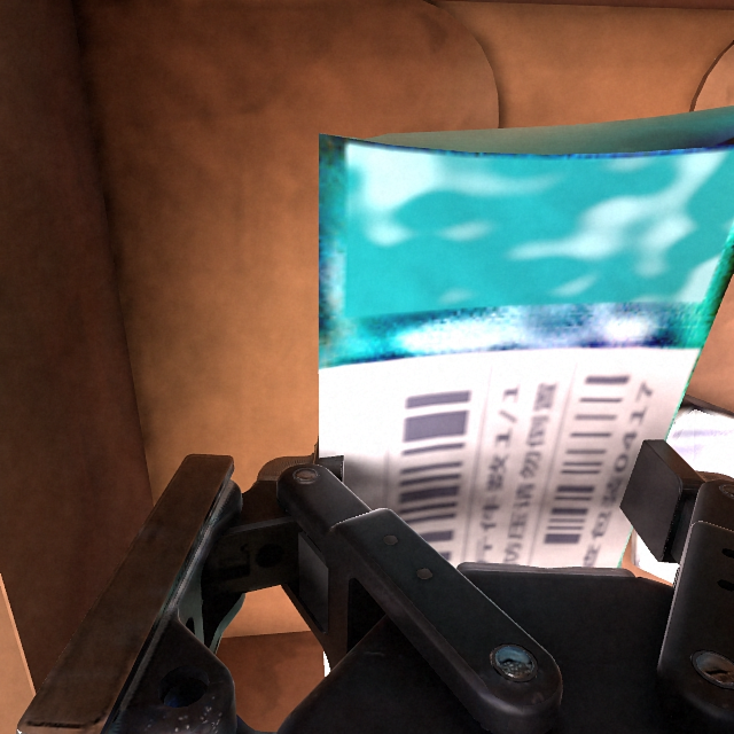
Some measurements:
Is the separation between the spot at (411, 247) and the camera under 200 millimeters?
yes
In terms of depth, which comes first from the camera: the spot at (190, 587) or the spot at (39, 166)?
the spot at (190, 587)
Give the depth of the spot at (694, 203) relative to the camera.
approximately 110 millimeters
how far the spot at (411, 247) from the spot at (694, 203)
approximately 56 millimeters
distance from camera to the spot at (617, 629)?
approximately 85 millimeters
Which is closer to the camera if you compare the spot at (506, 564) and the spot at (361, 112)?
the spot at (506, 564)
The spot at (617, 629) and the spot at (190, 587): distance?
approximately 65 millimeters
